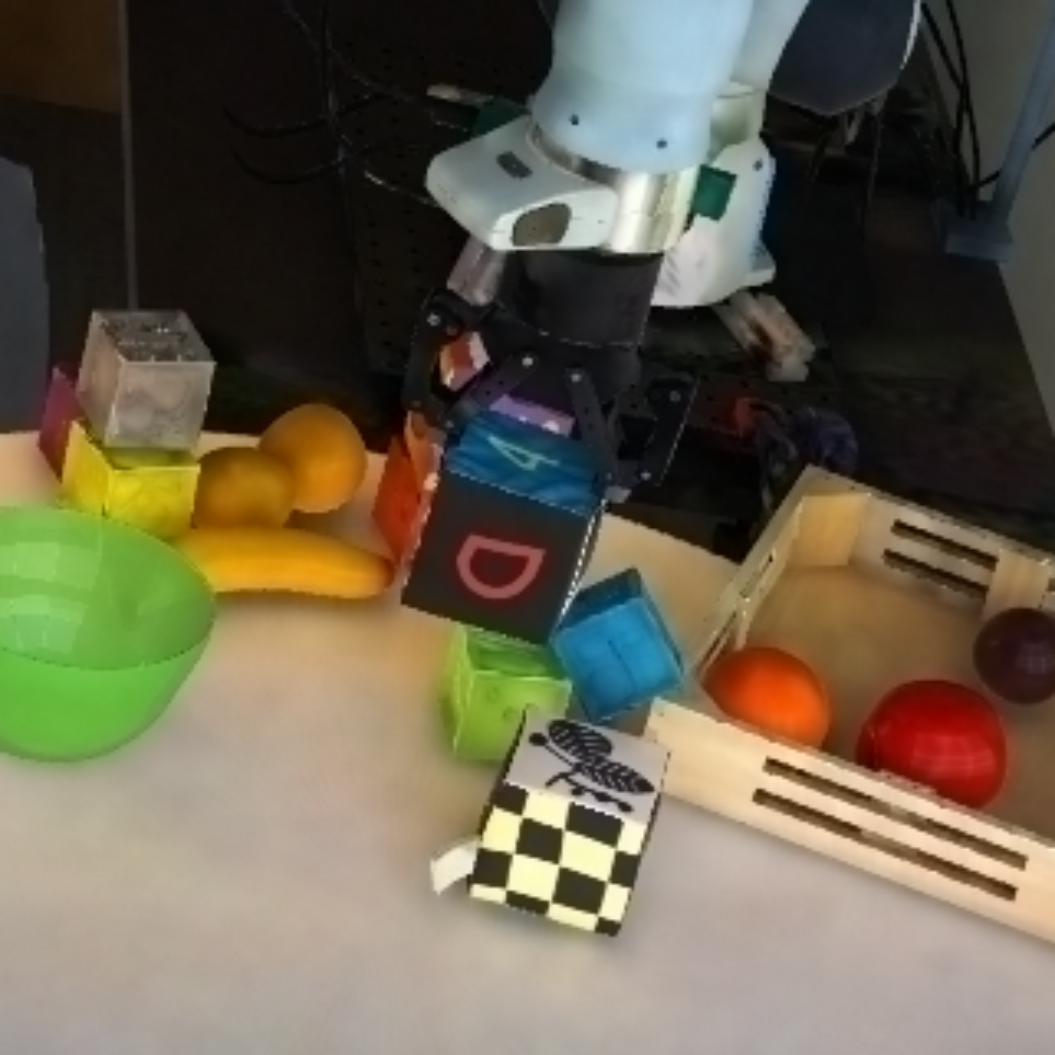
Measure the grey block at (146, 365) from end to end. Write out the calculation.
Physical size ≈ 7.5 cm
Edges: (141, 446), (150, 312)
Size in pixels = √((150 - 141)² + (446 - 312)²) = 134 px
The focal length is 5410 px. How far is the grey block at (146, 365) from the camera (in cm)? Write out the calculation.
Distance = focal length · physical size / size in pixels = 5410 · 7.5 / 134 = 302.8 cm
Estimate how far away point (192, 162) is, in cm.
345.8
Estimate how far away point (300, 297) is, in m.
3.332
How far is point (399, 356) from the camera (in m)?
3.267
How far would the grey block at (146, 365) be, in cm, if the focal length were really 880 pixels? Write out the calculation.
Distance = focal length · physical size / size in pixels = 880 · 7.5 / 134 = 49.3 cm
